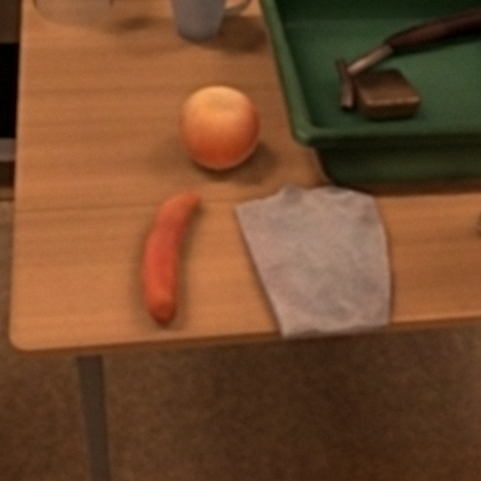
What's the minimum gripper opening that fits around the grey cloth? -> About 11.2 cm.
What is the depth value of the apple? -> Depth: 71.3 cm.
From where this photo was taken, how far away is the grey cloth? -> Depth: 67.7 cm.
Looking at the picture, what's the actual width of the apple? -> 6.9 cm wide.
